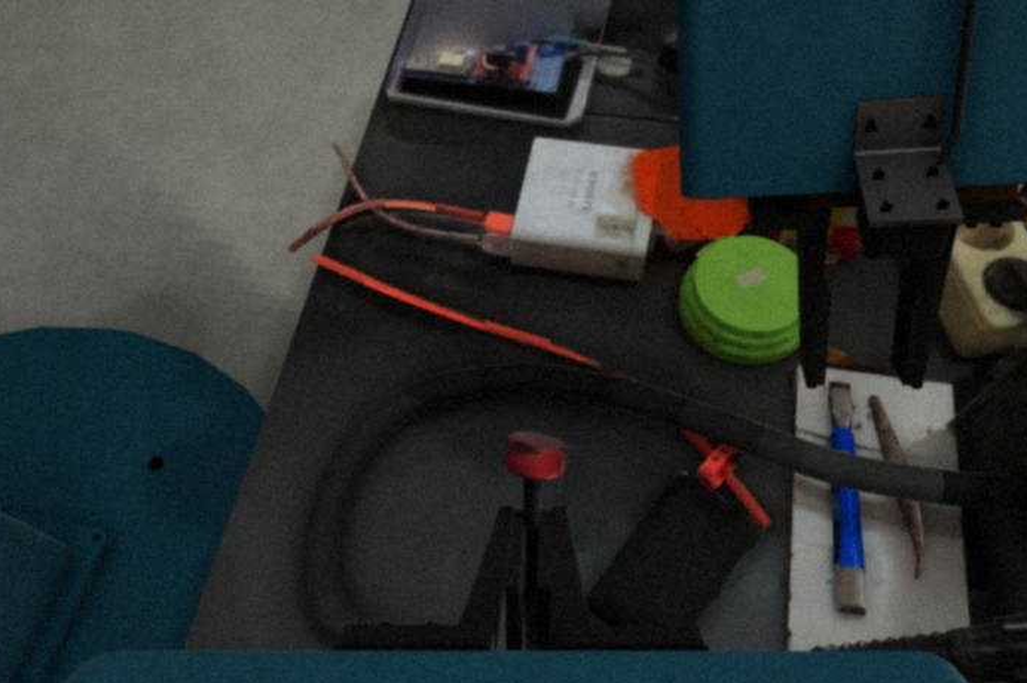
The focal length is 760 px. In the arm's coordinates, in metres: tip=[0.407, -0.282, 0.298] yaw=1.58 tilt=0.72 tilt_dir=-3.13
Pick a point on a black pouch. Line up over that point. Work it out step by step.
Black pouch: pixel (672, 566)
Going straight down, the gripper lands at: (544, 655)
Gap right in the image: about 0.065 m
Gap up in the image: about 0.041 m
Image right, in the arm's axes = (cos(yaw), sin(yaw)) = (cos(1.58), sin(1.58)) = (-0.009, 1.000)
Image up, in the arm's axes = (-sin(yaw), cos(yaw)) = (-1.000, -0.009)
Move = gap right * image right + gap up * image up = 0.065 * (-0.009, 1.000) + 0.041 * (-1.000, -0.009) = (-0.042, 0.065) m
Goal = tip + move = (0.407, -0.282) + (-0.042, 0.065) = (0.365, -0.217) m
Distance to move = sqrt((-0.042)^2 + 0.065^2) = 0.077 m
Lined up before the move (within 0.02 m)? 0.077 >= 0.02, so no
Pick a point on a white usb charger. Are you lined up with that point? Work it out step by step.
White usb charger: pixel (572, 232)
Going straight down, the gripper lands at: (544, 655)
Gap right in the image: about 0.017 m
Gap up in the image: about 0.245 m
Image right, in the arm's axes = (cos(yaw), sin(yaw)) = (cos(1.58), sin(1.58)) = (-0.009, 1.000)
Image up, in the arm's axes = (-sin(yaw), cos(yaw)) = (-1.000, -0.009)
Move = gap right * image right + gap up * image up = 0.017 * (-0.009, 1.000) + 0.245 * (-1.000, -0.009) = (-0.245, 0.015) m
Goal = tip + move = (0.407, -0.282) + (-0.245, 0.015) = (0.162, -0.267) m
Distance to move = sqrt((-0.245)^2 + 0.015^2) = 0.245 m
Lined up (within 0.02 m)? 0.245 >= 0.02, so no
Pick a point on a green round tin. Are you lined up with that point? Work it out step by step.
Green round tin: pixel (721, 348)
Going straight down, the gripper lands at: (544, 655)
Gap right in the image: about 0.105 m
Gap up in the image: about 0.171 m
Image right, in the arm's axes = (cos(yaw), sin(yaw)) = (cos(1.58), sin(1.58)) = (-0.009, 1.000)
Image up, in the arm's axes = (-sin(yaw), cos(yaw)) = (-1.000, -0.009)
Move = gap right * image right + gap up * image up = 0.105 * (-0.009, 1.000) + 0.171 * (-1.000, -0.009) = (-0.172, 0.103) m
Goal = tip + move = (0.407, -0.282) + (-0.172, 0.103) = (0.235, -0.179) m
Distance to move = sqrt((-0.172)^2 + 0.103^2) = 0.200 m
Lined up (within 0.02 m)? 0.200 >= 0.02, so no
